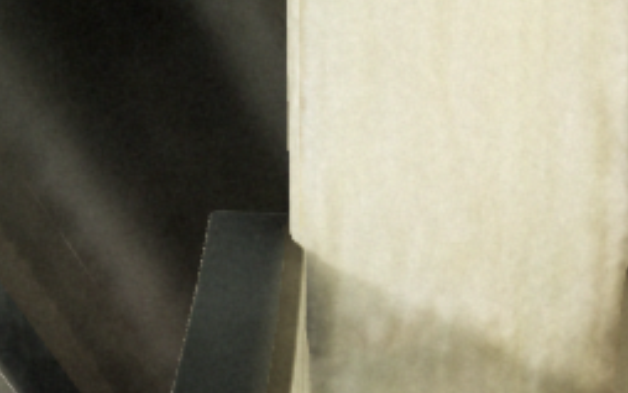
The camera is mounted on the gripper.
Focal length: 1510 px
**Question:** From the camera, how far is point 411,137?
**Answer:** about 9.9 centimeters

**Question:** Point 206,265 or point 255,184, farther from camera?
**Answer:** point 255,184

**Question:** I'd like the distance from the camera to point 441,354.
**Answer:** about 10.6 centimeters

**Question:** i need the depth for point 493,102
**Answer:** about 9.8 centimeters

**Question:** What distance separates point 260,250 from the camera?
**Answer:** about 10.3 centimeters

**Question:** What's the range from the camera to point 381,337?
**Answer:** about 10.6 centimeters

